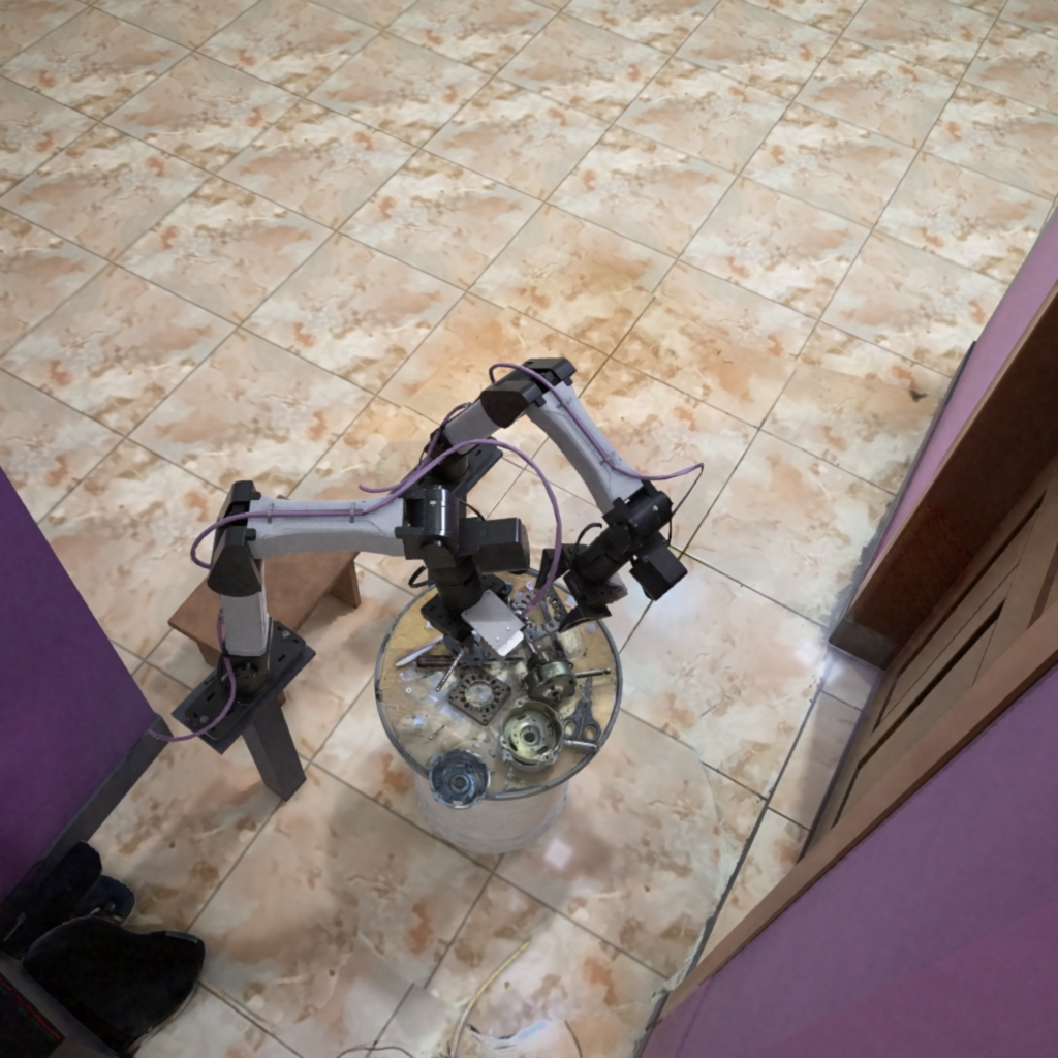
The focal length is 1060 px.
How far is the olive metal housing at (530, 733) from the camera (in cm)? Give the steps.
Real size ≈ 9.2 cm
Edge pixels: (518, 759), (545, 704)
Apparent size = √((545 - 518)² + (759 - 704)²) = 61 px
Distance from the camera = focal length · real size / apparent size = 1060 · 9.2 / 61 = 159.9 cm
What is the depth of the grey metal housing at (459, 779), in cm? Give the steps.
Real size ≈ 9.0 cm
Edge pixels: (459, 749), (459, 809)
Apparent size = 809 - 749 = 60 px
Distance from the camera = focal length · real size / apparent size = 1060 · 9.0 / 60 = 159.0 cm
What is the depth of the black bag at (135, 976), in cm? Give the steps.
Real size ≈ 23.9 cm
Edge pixels: (73, 918), (174, 1012)
Apparent size = √((174 - 73)² + (1012 - 918)²) = 138 px
Distance from the camera = focal length · real size / apparent size = 1060 · 23.9 / 138 = 183.6 cm
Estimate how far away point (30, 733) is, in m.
1.633
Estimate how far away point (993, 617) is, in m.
1.449
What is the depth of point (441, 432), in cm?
169.7
